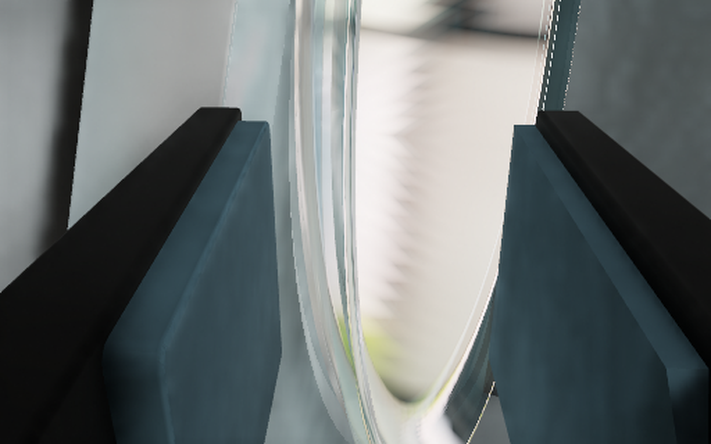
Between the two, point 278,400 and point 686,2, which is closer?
point 278,400

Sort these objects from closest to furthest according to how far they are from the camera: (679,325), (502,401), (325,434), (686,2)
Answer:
(679,325), (502,401), (325,434), (686,2)

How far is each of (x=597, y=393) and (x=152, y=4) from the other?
0.07 meters

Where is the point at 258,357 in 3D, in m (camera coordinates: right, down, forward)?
(-0.009, 0.012, 0.062)

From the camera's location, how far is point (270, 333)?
6.9cm

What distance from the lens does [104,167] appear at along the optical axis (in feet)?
0.29

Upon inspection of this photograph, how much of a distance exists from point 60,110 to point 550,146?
0.09 meters

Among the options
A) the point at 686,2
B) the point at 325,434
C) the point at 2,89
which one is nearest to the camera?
the point at 2,89

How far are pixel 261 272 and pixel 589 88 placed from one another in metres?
0.28

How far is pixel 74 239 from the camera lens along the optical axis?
4.1 cm

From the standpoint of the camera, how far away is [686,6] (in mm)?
298

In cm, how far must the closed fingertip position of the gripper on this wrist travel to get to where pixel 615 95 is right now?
27.0

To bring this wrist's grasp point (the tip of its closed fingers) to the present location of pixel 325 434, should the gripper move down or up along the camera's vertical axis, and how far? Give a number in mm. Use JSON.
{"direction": "down", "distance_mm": 43}

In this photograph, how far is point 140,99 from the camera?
0.09m

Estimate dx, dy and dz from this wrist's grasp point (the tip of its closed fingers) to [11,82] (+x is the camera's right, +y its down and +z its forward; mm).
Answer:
(-55, -24, 30)

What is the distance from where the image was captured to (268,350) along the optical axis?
68 mm

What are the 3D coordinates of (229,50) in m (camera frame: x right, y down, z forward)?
(-0.015, -0.021, 0.083)

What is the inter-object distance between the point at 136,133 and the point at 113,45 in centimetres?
1.2

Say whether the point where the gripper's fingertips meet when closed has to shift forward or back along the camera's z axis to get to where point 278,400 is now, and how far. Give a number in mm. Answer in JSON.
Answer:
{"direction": "forward", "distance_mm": 46}

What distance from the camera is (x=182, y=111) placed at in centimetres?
8.5

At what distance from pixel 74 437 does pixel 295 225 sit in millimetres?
94

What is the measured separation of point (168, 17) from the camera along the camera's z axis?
8.6 cm

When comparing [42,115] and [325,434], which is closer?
[42,115]

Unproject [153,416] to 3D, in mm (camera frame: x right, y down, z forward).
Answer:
(-10, 10, 34)

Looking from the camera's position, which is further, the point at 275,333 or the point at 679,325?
the point at 275,333

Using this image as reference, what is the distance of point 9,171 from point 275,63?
4.7 cm

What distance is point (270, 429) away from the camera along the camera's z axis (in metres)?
0.12
